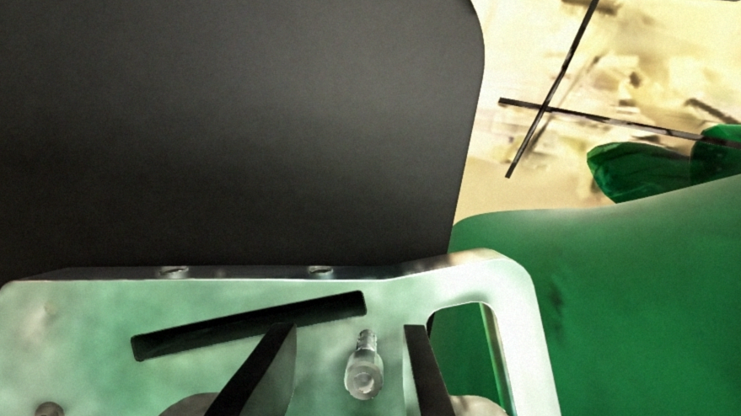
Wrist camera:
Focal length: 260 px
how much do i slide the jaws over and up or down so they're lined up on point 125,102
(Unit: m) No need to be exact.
left 0.11, up 0.10
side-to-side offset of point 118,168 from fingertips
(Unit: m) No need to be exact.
left 0.12
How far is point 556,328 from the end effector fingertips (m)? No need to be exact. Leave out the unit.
0.36
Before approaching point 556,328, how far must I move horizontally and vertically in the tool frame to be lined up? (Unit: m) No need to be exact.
right 0.24, down 0.13
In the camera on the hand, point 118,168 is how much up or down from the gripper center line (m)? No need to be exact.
up 0.06
